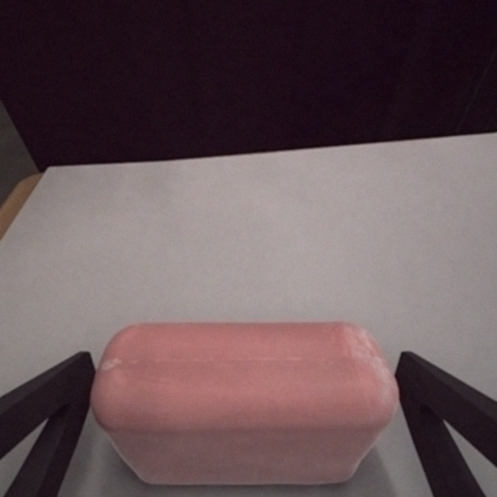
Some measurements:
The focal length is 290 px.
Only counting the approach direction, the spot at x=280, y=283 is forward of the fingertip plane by 7 cm.
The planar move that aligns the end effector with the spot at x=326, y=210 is 6 cm right and 1 cm up.
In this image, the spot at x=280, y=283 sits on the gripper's right.
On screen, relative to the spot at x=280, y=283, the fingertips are lower.
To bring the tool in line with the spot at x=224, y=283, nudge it left.
